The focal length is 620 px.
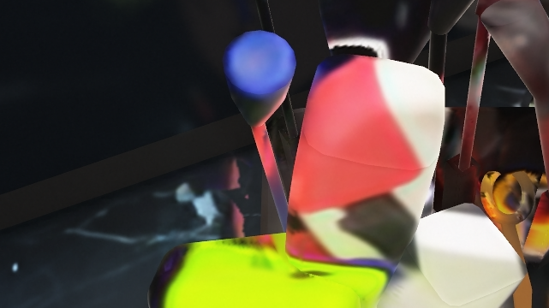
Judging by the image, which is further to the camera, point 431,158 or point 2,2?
point 2,2

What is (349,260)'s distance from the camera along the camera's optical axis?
0.531 ft

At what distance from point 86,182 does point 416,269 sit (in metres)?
0.22

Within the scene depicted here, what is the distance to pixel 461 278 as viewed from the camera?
15.3 centimetres

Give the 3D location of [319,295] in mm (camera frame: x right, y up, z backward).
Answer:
(13, -40, -176)

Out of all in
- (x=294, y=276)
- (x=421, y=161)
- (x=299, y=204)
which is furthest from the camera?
(x=294, y=276)

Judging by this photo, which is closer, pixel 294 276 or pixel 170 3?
pixel 294 276

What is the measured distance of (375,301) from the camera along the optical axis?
0.18m

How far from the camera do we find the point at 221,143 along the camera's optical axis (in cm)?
33.4

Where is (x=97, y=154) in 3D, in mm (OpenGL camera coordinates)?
(-89, 0, -312)

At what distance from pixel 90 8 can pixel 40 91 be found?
0.05m

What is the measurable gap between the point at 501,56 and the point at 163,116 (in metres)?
0.19

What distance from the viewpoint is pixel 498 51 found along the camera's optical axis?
0.34 metres

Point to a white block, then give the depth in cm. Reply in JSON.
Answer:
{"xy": [440, 303], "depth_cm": 15.0}

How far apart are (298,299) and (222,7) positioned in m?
0.14

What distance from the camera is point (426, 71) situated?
14.2cm

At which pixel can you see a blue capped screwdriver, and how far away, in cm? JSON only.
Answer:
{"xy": [259, 53], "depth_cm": 15.2}

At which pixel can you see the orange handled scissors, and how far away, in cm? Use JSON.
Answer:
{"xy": [528, 192], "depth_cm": 29.0}

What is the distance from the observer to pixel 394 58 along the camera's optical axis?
0.19m

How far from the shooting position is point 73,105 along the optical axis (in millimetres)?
284
